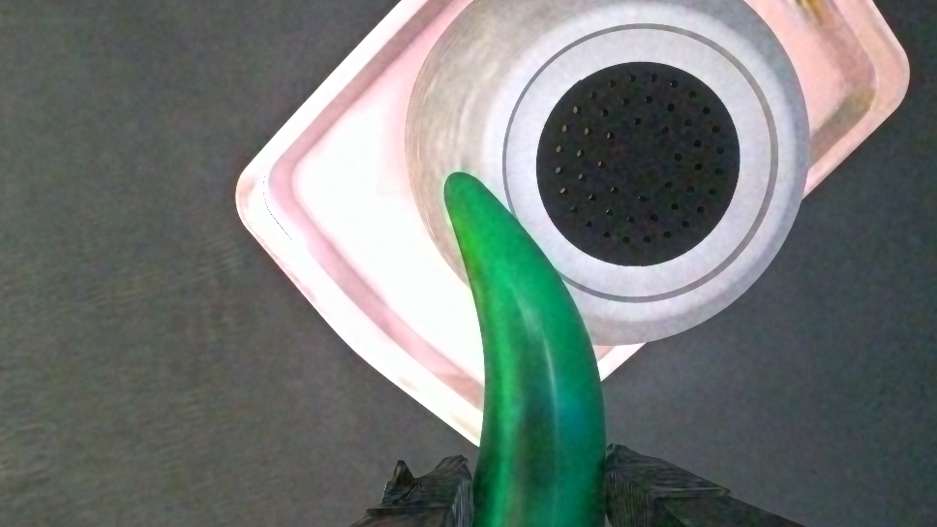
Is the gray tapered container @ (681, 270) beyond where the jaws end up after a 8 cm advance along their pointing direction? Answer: No
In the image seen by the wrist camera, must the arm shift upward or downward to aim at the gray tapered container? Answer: It's up.
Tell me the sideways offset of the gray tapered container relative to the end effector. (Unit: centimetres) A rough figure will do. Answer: Close to 4 cm to the right.
